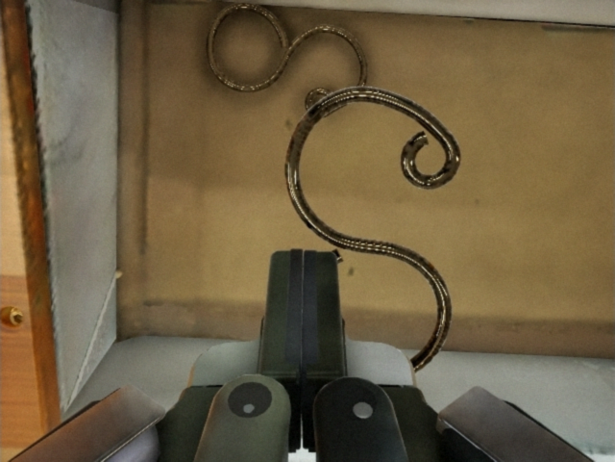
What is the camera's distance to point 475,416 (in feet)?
0.239

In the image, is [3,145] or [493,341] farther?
[493,341]

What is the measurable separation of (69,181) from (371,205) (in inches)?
5.05

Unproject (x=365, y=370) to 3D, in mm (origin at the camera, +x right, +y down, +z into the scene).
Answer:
(10, 24, 88)

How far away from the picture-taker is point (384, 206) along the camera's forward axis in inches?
9.50

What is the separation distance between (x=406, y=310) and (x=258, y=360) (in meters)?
0.166

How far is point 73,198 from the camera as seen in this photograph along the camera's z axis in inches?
7.11

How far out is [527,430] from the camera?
7.1 centimetres

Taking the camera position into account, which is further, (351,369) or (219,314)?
(219,314)

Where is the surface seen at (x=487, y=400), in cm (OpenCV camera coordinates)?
(2.6, 2.4, 7.5)

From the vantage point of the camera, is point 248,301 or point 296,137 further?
point 248,301

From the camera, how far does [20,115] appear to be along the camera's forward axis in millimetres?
142

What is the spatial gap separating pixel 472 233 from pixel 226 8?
0.486ft

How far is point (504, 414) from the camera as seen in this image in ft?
0.240

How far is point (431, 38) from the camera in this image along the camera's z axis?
0.229 m

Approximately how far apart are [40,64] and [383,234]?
154 millimetres

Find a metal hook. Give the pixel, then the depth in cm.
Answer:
[332, 99], 11.4 cm

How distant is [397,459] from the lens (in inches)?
2.68
